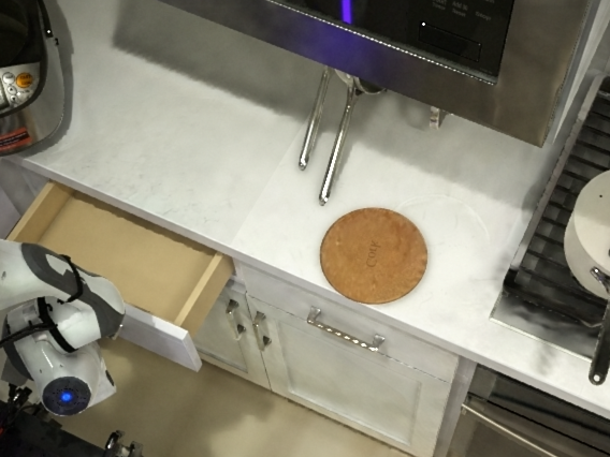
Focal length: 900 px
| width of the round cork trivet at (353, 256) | 0.18 m |
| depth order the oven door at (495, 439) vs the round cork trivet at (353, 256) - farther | The oven door |
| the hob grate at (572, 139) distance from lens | 1.60 m |
